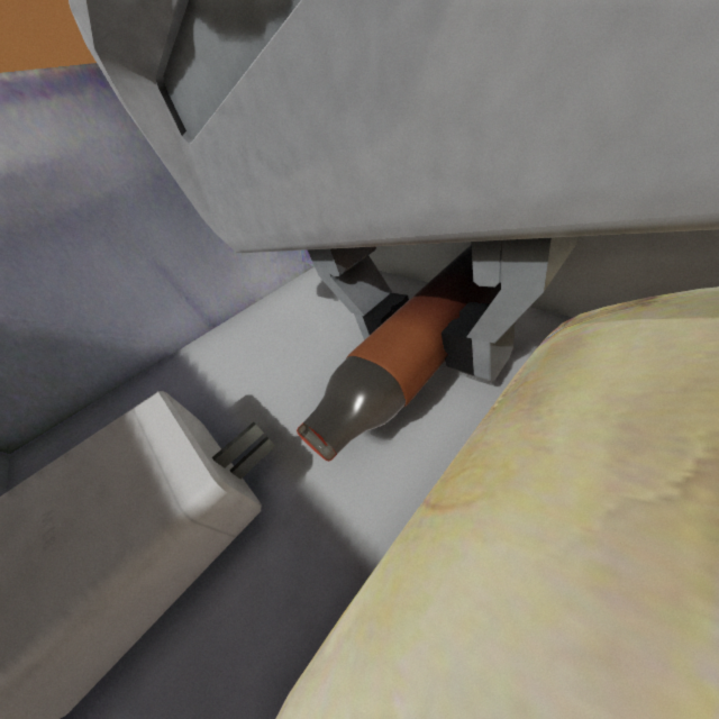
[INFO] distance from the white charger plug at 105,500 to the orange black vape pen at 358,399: 0.072 m
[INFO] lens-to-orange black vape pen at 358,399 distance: 0.068 m
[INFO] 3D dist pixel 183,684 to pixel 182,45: 0.160 m
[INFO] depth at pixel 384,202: 0.051 m
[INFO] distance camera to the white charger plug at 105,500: 0.067 m
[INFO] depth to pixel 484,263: 0.054 m
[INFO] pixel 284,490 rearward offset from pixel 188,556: 0.025 m
